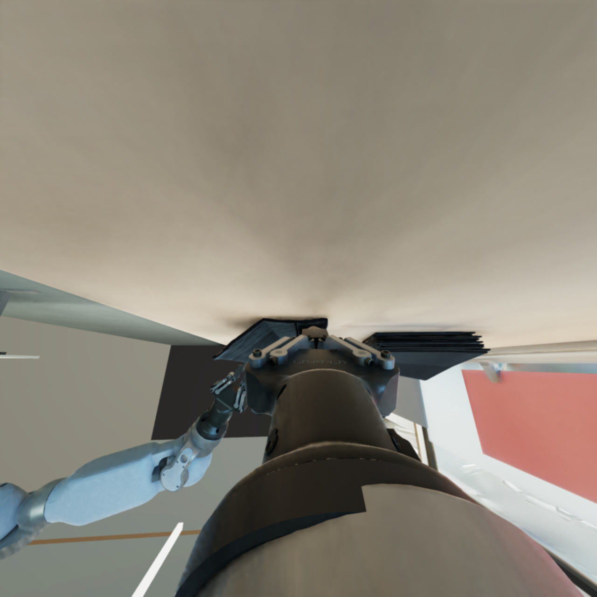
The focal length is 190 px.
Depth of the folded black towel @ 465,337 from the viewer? ~327 millimeters
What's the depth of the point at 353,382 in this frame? ~83 millimeters
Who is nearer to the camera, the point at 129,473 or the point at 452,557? the point at 452,557
